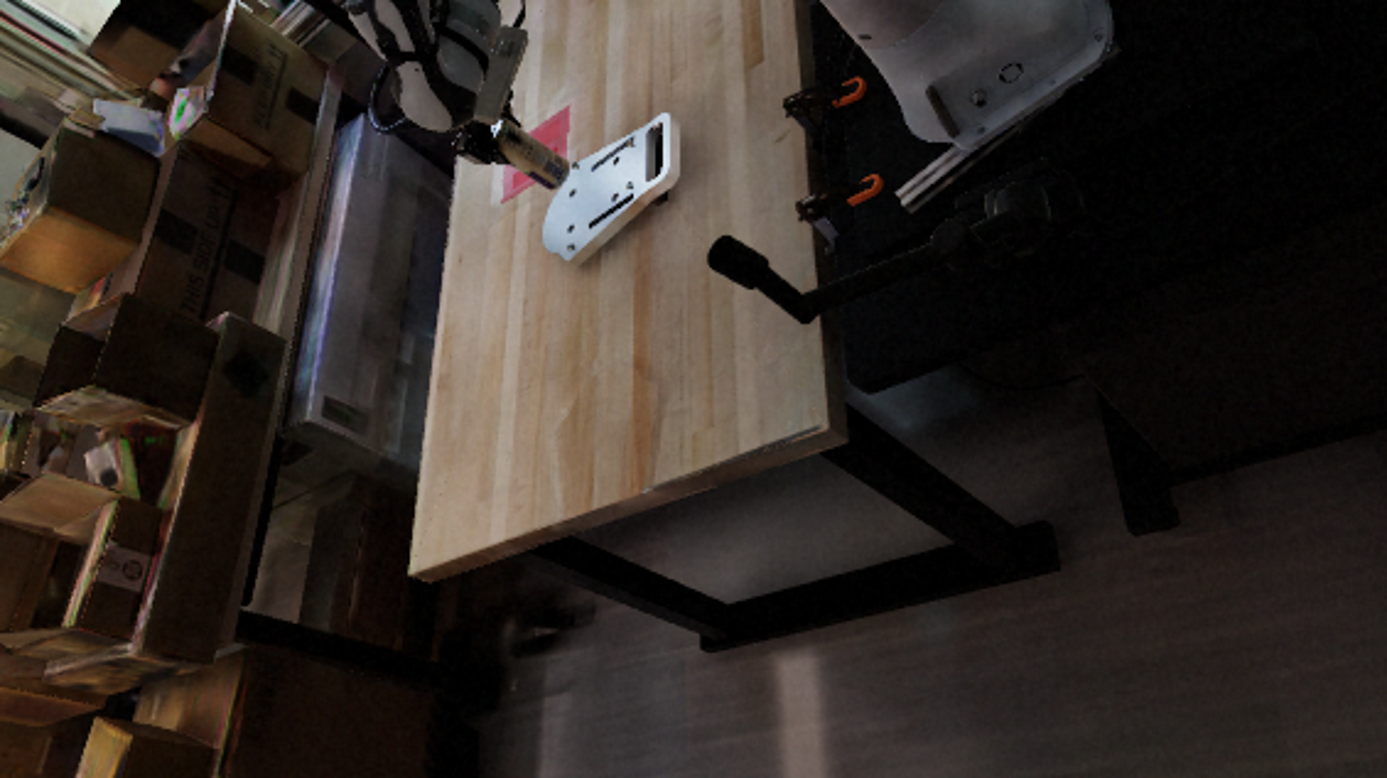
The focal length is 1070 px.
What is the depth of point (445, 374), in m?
1.770
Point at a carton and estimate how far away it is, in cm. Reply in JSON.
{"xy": [163, 45], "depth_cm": 261.6}
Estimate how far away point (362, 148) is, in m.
2.558
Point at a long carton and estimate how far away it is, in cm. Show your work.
Pixel: (241, 403)
Edge pixels: (117, 691), (283, 339)
Span in pixels = √((283 − 117)² + (691 − 339)²) = 389 px
Real span ≈ 77.1 cm
Depth = focal length × real span ÷ span in pixels = 1070 × 77.1 ÷ 389 = 212.1 cm
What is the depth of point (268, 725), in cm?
208.2
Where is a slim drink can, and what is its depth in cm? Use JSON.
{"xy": [519, 150], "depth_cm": 156.1}
